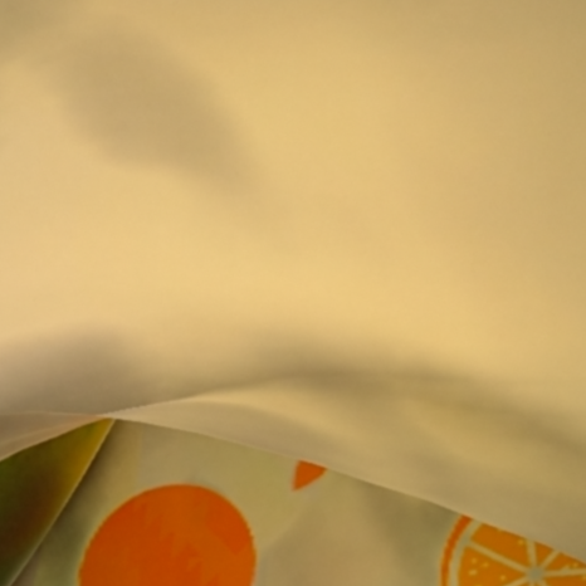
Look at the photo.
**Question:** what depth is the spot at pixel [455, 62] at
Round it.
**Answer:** I'd estimate 14 cm.

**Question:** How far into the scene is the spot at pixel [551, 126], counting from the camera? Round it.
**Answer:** Roughly 13 cm from the viewpoint.

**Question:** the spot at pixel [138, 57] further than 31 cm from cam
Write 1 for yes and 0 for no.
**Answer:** 0

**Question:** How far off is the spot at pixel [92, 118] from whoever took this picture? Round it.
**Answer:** It's 15 cm away.

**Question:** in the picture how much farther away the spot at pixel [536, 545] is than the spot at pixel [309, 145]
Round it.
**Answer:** By about 15 cm.

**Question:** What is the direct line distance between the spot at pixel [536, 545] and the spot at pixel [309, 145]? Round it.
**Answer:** That's roughly 17 cm.

